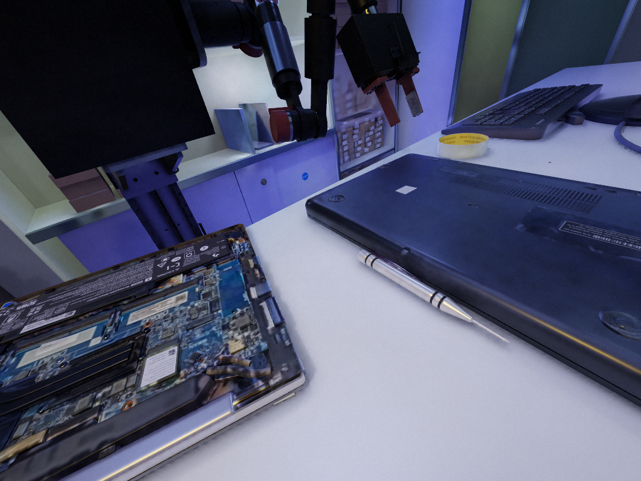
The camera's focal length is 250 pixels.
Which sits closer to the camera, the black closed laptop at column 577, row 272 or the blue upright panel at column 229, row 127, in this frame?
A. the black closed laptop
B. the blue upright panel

A.

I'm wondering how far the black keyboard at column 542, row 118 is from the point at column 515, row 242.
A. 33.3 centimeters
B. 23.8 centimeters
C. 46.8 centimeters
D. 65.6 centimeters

C.

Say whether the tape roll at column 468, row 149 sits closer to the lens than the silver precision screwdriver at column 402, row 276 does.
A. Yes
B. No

B.

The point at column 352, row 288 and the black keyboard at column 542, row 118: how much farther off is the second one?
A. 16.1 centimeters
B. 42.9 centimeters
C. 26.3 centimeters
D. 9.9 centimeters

C.

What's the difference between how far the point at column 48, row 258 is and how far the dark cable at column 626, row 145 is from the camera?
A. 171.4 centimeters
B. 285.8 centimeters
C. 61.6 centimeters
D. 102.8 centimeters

C.

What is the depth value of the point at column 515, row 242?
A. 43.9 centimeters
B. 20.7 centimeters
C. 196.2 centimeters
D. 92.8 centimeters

B.

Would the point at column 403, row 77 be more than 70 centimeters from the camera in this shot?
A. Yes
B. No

B.

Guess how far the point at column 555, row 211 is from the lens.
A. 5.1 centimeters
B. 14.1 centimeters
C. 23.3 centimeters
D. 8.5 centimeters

C.

